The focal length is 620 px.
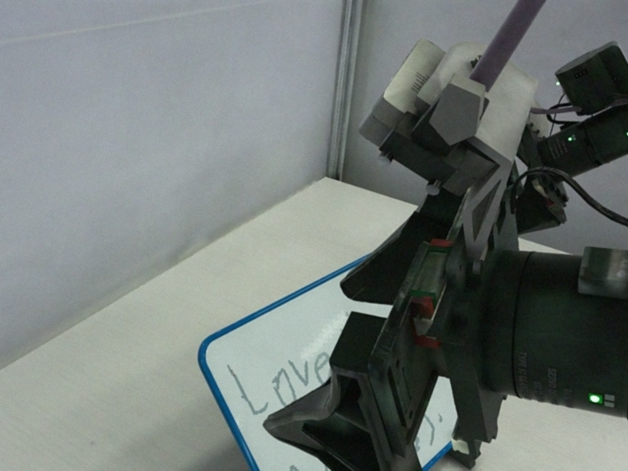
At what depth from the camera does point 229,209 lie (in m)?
1.064

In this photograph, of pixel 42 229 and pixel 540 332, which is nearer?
pixel 540 332

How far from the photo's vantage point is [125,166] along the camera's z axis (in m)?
0.814

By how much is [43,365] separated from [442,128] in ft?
2.191

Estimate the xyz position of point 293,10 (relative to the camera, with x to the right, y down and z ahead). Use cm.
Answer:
(-3.5, -38.1, 104.3)

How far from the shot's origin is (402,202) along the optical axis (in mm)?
1191

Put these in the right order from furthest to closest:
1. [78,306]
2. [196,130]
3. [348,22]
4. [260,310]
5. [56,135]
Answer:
1. [348,22]
2. [196,130]
3. [78,306]
4. [56,135]
5. [260,310]

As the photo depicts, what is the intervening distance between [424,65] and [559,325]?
0.324 ft

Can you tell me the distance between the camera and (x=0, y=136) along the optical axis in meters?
0.643

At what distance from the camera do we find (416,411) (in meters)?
0.221

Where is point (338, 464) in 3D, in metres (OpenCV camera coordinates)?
(0.011, 0.100, 0.269)

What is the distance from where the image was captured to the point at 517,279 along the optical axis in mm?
223

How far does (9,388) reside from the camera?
0.673 m

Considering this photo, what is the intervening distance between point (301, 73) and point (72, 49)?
20.24 inches

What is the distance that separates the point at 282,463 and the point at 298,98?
0.776 metres

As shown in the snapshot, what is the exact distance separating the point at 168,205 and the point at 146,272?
107 mm

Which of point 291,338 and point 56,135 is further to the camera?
point 56,135

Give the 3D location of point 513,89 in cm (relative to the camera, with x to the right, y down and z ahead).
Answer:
(6.6, -4.8, 20.4)

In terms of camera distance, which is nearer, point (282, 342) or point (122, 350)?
point (282, 342)

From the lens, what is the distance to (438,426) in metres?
0.625

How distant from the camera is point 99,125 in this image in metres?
0.754

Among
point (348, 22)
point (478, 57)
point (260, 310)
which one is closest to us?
point (478, 57)

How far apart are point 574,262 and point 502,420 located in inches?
20.79
